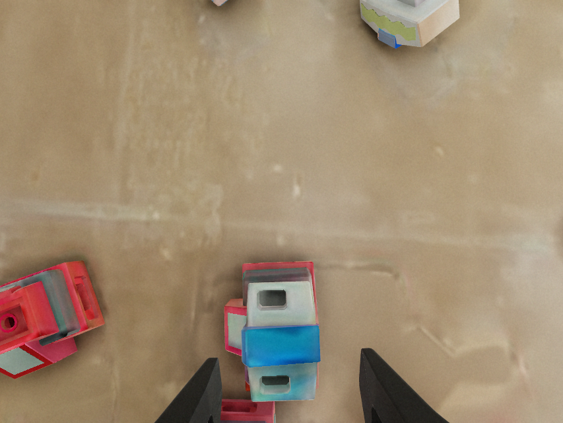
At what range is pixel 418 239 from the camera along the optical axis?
0.169 m

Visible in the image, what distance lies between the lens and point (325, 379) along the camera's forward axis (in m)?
0.163

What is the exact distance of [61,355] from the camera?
15.2cm

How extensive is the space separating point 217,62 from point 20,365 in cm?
14.8

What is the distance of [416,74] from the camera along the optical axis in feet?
0.576

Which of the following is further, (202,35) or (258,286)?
(202,35)

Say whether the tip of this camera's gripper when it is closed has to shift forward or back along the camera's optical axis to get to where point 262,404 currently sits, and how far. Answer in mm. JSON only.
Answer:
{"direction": "forward", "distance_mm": 44}

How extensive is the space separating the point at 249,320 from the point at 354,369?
66mm

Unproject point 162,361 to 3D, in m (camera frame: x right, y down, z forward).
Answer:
(-0.051, 0.064, 0.163)

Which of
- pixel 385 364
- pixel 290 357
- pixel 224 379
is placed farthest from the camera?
pixel 224 379

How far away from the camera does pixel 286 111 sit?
0.174m

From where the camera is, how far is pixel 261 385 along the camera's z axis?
0.127 m

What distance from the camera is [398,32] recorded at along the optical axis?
0.159 m

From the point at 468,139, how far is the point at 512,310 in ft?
0.248

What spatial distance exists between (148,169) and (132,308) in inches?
2.43

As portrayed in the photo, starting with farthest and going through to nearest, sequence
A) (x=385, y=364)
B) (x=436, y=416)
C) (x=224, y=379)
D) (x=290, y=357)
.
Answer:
1. (x=224, y=379)
2. (x=290, y=357)
3. (x=385, y=364)
4. (x=436, y=416)

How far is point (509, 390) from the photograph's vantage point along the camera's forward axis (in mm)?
163

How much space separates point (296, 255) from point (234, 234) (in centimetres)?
2.9

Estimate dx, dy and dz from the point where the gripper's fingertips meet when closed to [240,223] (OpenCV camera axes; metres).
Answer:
(-0.020, -0.041, 0.057)

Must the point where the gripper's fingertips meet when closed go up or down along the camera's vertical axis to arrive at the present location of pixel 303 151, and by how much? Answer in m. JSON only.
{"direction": "up", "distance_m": 0.073}

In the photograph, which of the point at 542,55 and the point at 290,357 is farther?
the point at 542,55

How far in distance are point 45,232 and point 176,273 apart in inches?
2.44

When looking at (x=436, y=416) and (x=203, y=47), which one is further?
(x=203, y=47)

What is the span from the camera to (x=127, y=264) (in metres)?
0.167

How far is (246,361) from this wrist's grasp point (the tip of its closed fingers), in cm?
1.3

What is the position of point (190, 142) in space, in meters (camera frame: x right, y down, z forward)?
(-0.041, -0.031, 0.173)

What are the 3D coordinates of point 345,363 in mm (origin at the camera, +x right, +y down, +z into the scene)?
(27, 64, 164)
